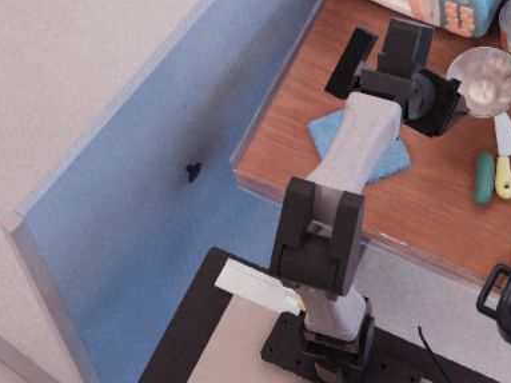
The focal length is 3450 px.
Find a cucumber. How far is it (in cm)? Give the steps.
Pixel: (482, 167)
Edges: (482, 205), (487, 152)
Size in the image = √((487 - 482)² + (205 - 152)²) = 53 px
Real size ≈ 7.1 cm
Distance = focal length × real size / size in the image = 3450 × 7.1 / 53 = 462.2 cm
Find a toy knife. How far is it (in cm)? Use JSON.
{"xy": [503, 132], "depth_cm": 446.7}
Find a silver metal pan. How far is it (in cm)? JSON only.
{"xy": [492, 92], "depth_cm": 442.1}
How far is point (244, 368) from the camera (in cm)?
435.9
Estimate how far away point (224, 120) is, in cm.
465.0
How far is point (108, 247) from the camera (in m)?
4.57
